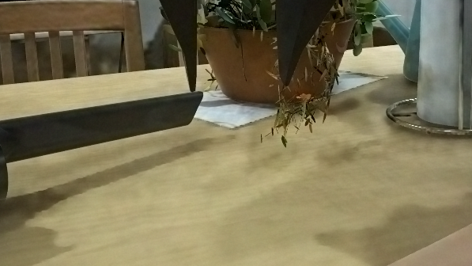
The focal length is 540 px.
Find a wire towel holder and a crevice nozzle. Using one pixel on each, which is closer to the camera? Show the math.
Wire towel holder: at (452, 131), depth ≈ 50.8 cm
Crevice nozzle: at (28, 129), depth ≈ 41.1 cm
Compare the depths: 41.1 < 50.8
Closer: crevice nozzle
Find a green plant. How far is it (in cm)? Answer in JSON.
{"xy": [222, 42], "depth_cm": 61.5}
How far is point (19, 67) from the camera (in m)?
2.04
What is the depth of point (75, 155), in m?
0.50
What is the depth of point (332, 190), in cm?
40.3
